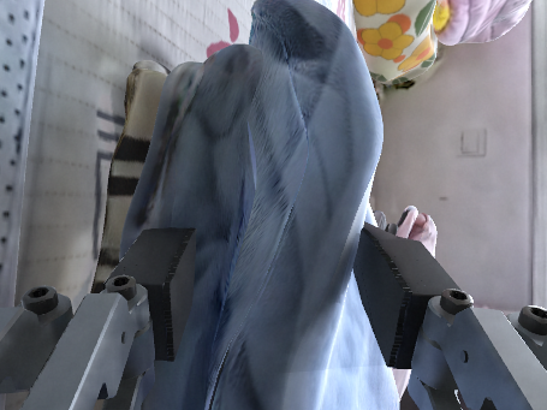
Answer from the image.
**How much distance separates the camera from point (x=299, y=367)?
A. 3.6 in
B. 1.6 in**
A

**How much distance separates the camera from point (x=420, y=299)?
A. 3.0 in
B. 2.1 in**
A

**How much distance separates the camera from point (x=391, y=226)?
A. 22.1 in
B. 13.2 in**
A

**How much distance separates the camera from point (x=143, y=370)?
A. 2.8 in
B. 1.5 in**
A

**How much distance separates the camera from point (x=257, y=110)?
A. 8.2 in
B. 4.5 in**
B

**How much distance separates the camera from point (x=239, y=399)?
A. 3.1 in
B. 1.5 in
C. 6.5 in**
A

